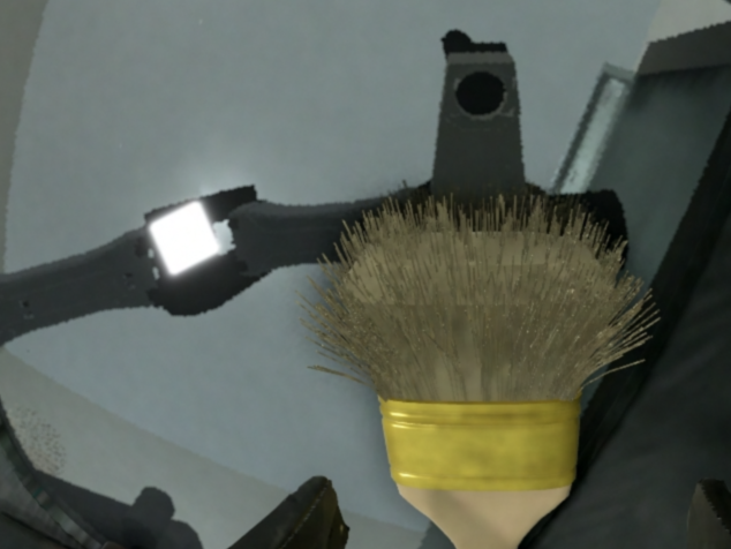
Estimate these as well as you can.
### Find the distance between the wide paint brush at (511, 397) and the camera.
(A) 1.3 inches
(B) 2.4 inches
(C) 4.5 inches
C

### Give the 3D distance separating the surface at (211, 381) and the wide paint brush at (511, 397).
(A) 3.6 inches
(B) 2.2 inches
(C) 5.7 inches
A

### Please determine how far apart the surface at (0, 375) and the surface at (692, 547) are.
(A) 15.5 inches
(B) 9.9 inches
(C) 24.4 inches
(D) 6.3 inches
B

